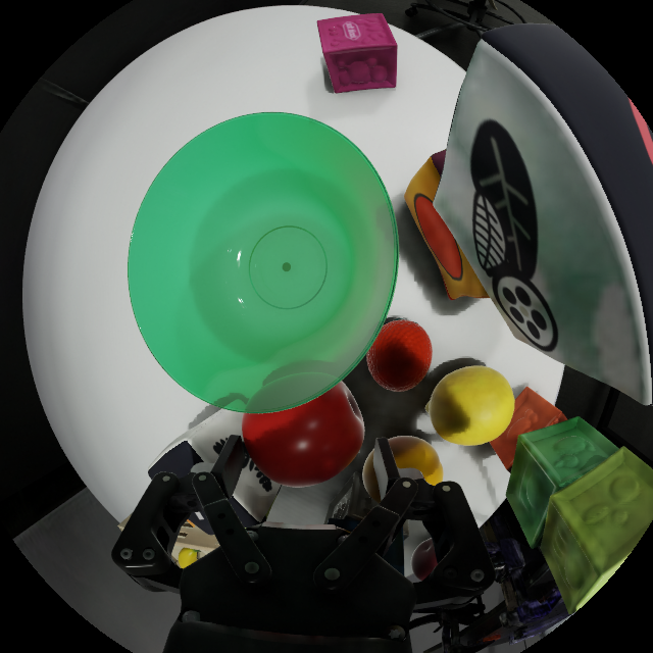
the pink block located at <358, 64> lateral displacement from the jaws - 0.036 metres right
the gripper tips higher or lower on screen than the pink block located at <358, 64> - lower
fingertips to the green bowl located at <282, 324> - 0.083 metres
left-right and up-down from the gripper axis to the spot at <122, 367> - 0.234 metres left, 0.003 metres up
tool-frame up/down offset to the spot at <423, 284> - 0.097 metres up
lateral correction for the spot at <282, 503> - 0.035 metres left
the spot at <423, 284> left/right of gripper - right
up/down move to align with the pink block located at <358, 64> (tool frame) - 0.270 metres up
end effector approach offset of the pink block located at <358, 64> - 0.028 metres
